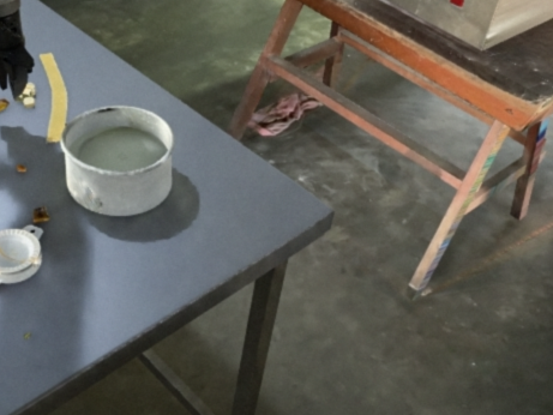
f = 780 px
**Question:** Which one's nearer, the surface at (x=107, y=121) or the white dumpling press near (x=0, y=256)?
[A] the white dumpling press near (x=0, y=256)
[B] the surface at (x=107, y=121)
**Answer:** [A]

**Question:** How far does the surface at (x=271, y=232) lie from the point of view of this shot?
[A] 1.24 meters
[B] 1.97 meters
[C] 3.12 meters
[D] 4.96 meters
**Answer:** [A]

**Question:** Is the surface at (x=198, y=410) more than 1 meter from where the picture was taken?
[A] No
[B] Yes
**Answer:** [B]

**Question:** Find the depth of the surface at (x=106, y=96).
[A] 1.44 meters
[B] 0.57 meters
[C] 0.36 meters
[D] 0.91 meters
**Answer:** [A]

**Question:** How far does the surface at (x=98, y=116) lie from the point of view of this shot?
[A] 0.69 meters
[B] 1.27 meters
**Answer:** [B]

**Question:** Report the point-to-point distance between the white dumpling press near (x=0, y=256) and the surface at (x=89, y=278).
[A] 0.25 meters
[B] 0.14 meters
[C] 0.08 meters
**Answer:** [B]

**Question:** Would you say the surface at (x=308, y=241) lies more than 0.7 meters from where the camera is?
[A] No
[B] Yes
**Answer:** [B]

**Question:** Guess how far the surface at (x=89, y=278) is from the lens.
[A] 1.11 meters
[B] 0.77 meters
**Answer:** [A]

